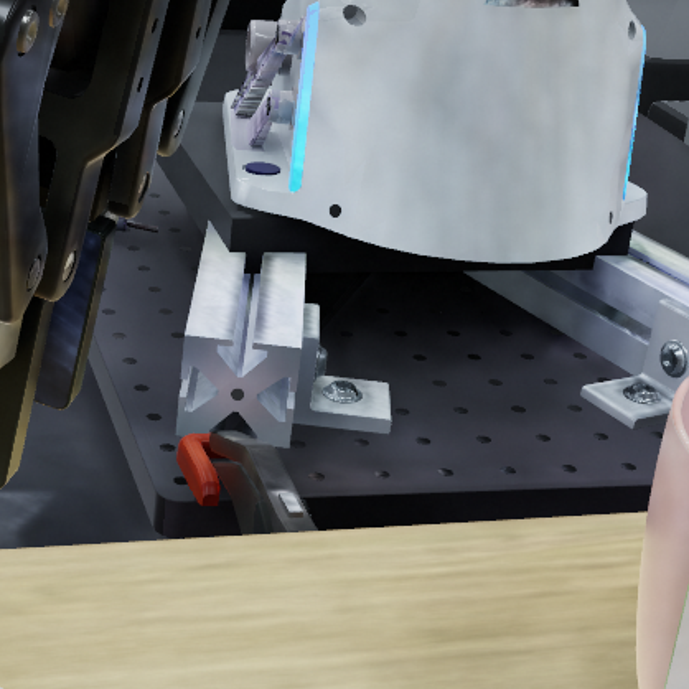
<question>The surface at (376,188) is how far from the camera? Give it in centimeters.</question>
<answer>65.1 cm</answer>
<question>How far is the surface at (187,266) located from the surface at (248,655)? Give it in centimeters.</question>
<answer>36.5 cm</answer>
<question>Camera distance of the surface at (248,655)? Give it in centimeters.</question>
<answer>42.7 cm</answer>
<question>Let me know the depth of the surface at (206,640). Give it in centimeters.</question>
<answer>43.2 cm</answer>
<question>Estimate the real-world distance between the surface at (376,188) and the surface at (206,640). Give it in centimeters.</question>
<answer>26.5 cm</answer>
